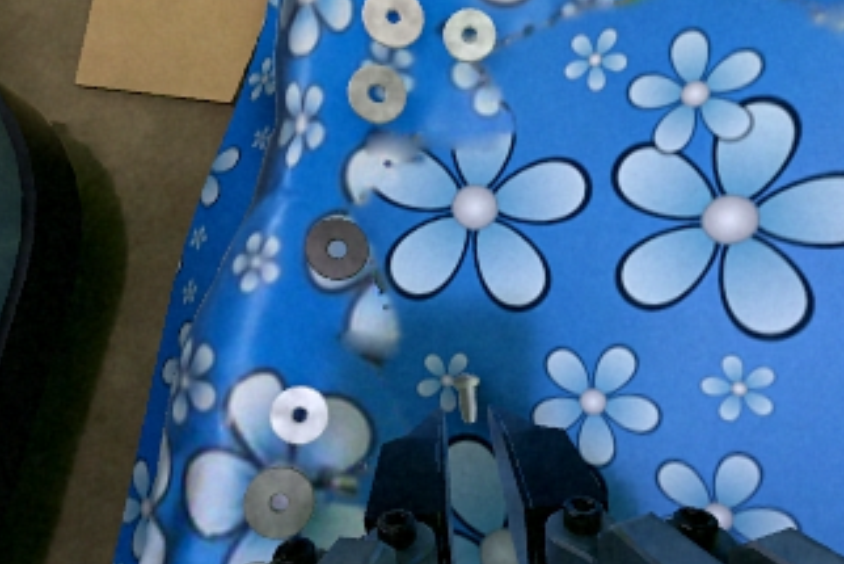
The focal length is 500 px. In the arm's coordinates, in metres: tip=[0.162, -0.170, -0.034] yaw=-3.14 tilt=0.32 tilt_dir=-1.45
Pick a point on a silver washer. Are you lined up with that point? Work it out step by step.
Silver washer: pixel (391, 38)
Spot straight below the gripper: (466, 412)
Offset right in the image ≈ -0.012 m
Offset up in the image ≈ 0.116 m
Image right, in the arm's axes = (cos(yaw), sin(yaw)) = (cos(-3.14), sin(-3.14)) = (-1.000, -0.002)
Image up, in the arm's axes = (-sin(yaw), cos(yaw)) = (0.002, -1.000)
Move = offset right × image right + offset up × image up = -0.012 × (-1.000, -0.002) + 0.116 × (0.002, -1.000) = (0.012, -0.116) m
Target = tip + move = (0.162, -0.170) + (0.012, -0.116) = (0.174, -0.286) m
Length of the move = √(0.012² + (-0.116)²) = 0.117 m
Lined up (within 0.02 m)? 0.117 ≥ 0.02, so no
